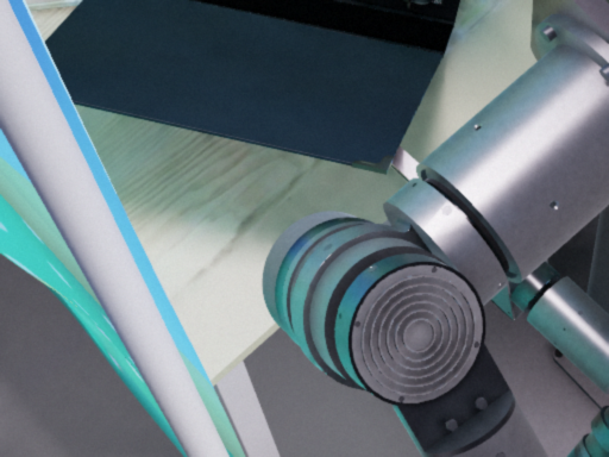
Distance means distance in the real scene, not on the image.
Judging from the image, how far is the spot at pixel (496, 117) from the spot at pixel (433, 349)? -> 16 cm
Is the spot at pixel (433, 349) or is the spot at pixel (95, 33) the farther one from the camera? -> the spot at pixel (95, 33)
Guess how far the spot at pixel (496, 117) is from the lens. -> 150 cm
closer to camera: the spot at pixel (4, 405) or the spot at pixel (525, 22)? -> the spot at pixel (525, 22)
